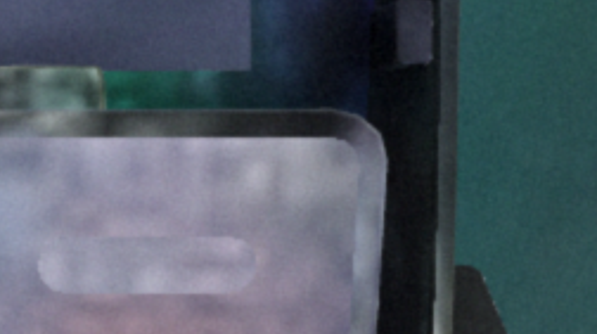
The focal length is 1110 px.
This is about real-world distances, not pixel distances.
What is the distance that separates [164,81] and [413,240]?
0.84 inches

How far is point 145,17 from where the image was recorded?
0.267 feet

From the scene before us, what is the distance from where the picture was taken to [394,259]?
3.33 inches

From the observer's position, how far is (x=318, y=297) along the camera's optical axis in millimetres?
70

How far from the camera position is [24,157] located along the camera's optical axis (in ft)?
0.218

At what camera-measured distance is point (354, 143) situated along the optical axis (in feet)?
0.224

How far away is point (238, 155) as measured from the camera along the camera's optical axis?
0.222ft

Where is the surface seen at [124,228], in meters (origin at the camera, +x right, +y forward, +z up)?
(-0.011, 0.068, -0.004)

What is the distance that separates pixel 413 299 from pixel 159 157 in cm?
2.3

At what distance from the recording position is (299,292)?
0.069 metres

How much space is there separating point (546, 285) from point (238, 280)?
22.4cm

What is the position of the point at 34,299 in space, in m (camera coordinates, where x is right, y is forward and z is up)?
(-0.016, 0.068, -0.008)

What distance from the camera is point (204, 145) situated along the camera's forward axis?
67 millimetres

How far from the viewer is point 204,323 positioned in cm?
6.9

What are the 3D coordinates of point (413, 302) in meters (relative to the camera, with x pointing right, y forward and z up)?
(0.008, 0.080, -0.010)
